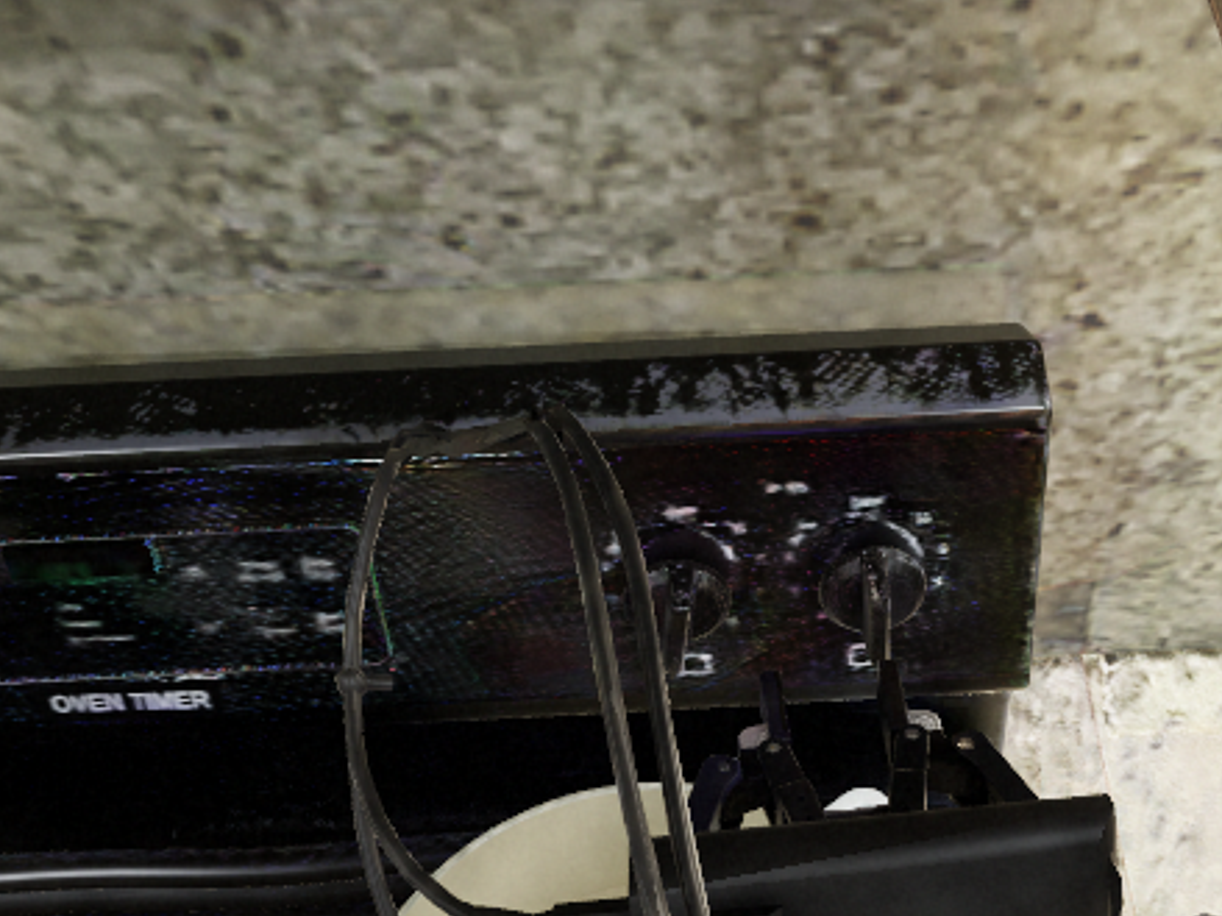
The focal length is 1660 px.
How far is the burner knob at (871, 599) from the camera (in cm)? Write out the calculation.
Actual size: about 4.1 cm
Edge pixels: (842, 626), (915, 561)
Apparent size = sqrt((915 - 842)^2 + (626 - 561)^2) = 98 px
Distance from the camera = focal length * actual size / apparent size = 1660 * 4.1 / 98 = 69.4 cm
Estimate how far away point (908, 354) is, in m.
0.650
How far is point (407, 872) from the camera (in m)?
0.460
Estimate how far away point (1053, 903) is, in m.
0.442
